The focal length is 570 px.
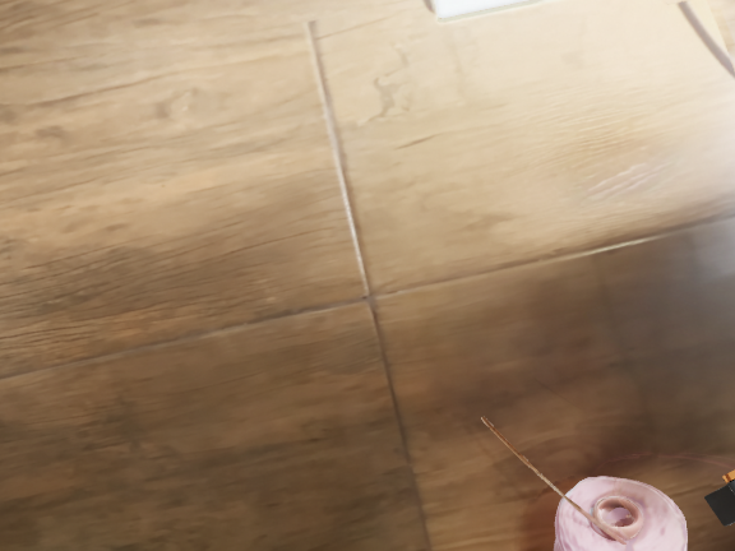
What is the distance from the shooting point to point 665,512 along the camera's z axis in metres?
0.467

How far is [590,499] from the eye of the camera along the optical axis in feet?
1.619

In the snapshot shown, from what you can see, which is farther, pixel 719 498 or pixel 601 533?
pixel 601 533

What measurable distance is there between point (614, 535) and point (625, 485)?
65mm

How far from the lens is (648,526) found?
1.497 feet

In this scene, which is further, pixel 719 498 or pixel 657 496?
pixel 657 496

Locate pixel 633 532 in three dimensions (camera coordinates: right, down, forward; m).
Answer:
(0.223, 0.210, 0.452)

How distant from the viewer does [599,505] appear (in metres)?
0.481

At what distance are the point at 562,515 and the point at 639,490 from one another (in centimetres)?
7.4

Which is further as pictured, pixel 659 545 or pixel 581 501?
pixel 581 501

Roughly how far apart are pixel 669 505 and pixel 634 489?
30 millimetres

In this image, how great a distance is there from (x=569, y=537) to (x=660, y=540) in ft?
0.231

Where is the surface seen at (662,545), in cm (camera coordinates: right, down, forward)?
(24.2, 21.6, 44.1)

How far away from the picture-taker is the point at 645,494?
486mm

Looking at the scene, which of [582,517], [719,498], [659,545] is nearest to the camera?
[719,498]

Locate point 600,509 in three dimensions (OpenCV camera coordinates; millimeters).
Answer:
(207, 202, 479)

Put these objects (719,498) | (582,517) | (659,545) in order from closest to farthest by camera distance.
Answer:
(719,498) < (659,545) < (582,517)

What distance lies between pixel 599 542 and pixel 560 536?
0.110 ft

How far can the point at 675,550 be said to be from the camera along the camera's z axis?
44.0cm

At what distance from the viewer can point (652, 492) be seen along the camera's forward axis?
487mm

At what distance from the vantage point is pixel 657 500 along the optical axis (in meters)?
0.479

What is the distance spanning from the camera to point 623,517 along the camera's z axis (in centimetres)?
48.2

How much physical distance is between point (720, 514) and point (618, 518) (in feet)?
0.381
